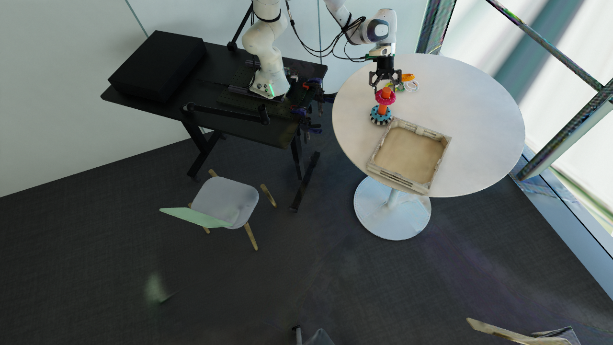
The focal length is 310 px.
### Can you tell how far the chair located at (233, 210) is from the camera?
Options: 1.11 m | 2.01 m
2.01 m

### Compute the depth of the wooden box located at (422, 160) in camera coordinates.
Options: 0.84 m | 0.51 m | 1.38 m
1.38 m

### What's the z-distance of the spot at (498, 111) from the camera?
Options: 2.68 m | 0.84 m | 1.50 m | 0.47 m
1.50 m

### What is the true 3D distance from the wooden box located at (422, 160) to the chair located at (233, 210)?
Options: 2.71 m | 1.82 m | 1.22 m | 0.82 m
1.22 m

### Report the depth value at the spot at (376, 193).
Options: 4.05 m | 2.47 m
2.47 m

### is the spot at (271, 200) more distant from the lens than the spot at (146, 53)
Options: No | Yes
Yes

